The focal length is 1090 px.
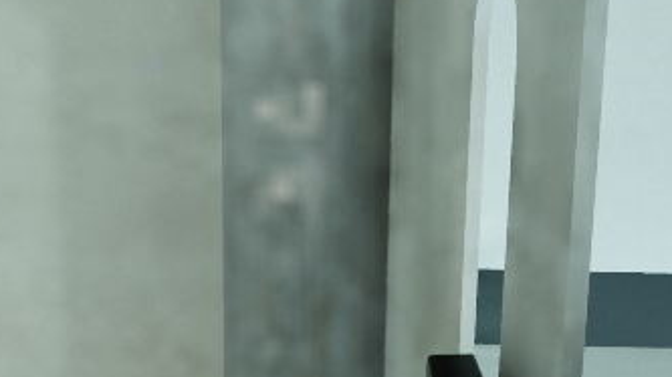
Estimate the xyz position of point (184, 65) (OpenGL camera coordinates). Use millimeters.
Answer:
(-38, 31, -270)

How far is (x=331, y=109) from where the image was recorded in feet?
0.936

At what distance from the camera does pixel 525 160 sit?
15.0 centimetres

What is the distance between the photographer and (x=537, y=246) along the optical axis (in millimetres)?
143

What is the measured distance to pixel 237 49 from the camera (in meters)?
0.271

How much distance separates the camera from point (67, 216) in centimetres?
27.7

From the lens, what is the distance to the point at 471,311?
7.65 inches

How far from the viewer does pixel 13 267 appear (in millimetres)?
279

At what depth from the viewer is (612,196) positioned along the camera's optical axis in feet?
5.295

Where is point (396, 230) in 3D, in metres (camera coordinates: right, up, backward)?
(0.015, -0.011, -0.276)

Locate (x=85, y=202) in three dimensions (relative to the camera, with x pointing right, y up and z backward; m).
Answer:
(-0.064, -0.004, -0.276)

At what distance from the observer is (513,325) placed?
15.6 cm
